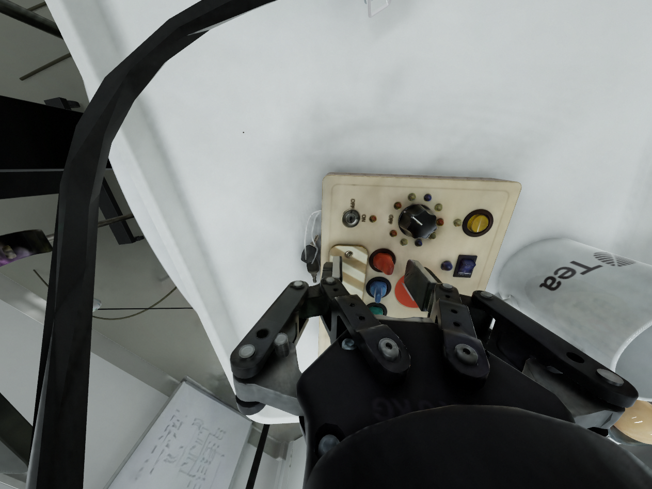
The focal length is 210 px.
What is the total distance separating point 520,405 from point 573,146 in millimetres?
222

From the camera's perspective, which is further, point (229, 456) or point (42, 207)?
point (229, 456)

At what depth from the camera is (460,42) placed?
150mm

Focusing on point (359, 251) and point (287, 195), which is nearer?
point (359, 251)

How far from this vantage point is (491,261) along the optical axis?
0.176m

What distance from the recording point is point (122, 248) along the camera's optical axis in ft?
3.507

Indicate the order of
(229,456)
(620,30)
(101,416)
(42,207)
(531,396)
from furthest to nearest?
(229,456), (101,416), (42,207), (620,30), (531,396)

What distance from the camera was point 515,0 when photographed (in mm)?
140

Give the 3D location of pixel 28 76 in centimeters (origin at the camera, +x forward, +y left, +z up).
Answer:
(81.2, 115.7, 65.7)

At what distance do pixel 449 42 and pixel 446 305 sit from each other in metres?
0.187

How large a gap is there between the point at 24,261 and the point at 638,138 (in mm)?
2124

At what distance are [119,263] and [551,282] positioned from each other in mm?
1579

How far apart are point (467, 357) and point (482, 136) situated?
0.184m

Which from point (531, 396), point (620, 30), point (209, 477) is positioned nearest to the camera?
point (531, 396)

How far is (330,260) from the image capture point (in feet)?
0.588

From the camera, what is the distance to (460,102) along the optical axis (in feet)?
0.533

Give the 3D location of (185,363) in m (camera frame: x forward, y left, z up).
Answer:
(1.348, 0.904, -0.766)

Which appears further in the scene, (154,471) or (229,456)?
(229,456)

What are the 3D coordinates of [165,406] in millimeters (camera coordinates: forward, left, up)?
(1218, 928, -946)

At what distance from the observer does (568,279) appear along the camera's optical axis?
0.513 ft

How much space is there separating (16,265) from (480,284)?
2.068 m

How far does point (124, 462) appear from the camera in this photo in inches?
39.16

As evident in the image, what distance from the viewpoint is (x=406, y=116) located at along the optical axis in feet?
0.552
